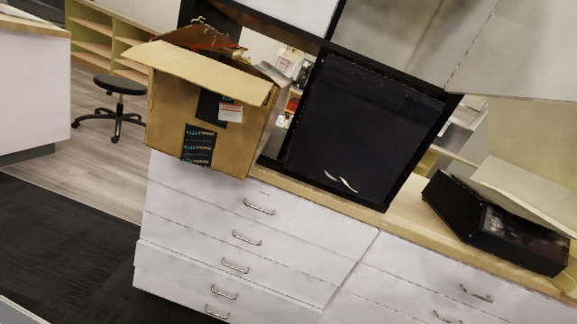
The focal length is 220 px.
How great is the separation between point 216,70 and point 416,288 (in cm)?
90.8

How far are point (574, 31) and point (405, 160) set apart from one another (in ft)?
1.20

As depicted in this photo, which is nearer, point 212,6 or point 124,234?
point 212,6

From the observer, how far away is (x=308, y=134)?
61.0cm

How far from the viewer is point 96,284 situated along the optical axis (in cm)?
100.2

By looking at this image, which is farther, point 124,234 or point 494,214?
point 124,234

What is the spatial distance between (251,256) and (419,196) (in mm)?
823

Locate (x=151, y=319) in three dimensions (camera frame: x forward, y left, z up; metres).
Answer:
(0.963, 0.599, -0.690)

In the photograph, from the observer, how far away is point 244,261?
820 mm

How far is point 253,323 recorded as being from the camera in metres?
0.94

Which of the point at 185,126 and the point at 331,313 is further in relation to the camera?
the point at 331,313

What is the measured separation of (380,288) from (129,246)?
4.200ft

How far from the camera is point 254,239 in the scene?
30.64 inches

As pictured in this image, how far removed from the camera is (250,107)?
1.476 feet

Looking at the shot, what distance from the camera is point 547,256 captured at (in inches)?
27.75

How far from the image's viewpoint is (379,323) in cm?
84.4

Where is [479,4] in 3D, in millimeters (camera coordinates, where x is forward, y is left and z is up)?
(573, -495, 408)
